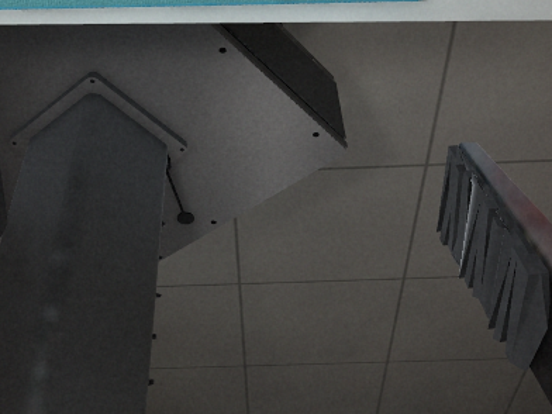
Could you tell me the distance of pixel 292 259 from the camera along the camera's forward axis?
6.396ft

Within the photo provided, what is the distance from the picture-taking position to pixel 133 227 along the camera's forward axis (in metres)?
0.878

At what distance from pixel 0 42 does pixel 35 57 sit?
47 millimetres

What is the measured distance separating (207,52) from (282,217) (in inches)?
36.65

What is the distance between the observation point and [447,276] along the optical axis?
2.037 m

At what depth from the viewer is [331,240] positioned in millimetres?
1894

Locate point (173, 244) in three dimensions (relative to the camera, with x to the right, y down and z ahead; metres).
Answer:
(-0.173, 0.062, 1.213)

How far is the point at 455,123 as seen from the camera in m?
1.606

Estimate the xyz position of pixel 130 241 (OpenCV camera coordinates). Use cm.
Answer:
(-17.6, 4.1, 86.2)

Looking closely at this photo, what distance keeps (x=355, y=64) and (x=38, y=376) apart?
3.244 feet

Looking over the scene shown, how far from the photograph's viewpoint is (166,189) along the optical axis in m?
1.111

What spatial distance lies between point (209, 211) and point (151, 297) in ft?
1.067

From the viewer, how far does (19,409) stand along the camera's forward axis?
654 millimetres

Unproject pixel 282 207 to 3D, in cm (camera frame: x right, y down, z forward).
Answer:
(1.4, 0.0, 179.0)

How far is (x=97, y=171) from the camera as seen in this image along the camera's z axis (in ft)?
2.858

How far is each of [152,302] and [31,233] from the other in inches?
6.41

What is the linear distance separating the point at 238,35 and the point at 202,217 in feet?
1.120

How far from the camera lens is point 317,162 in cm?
108.4
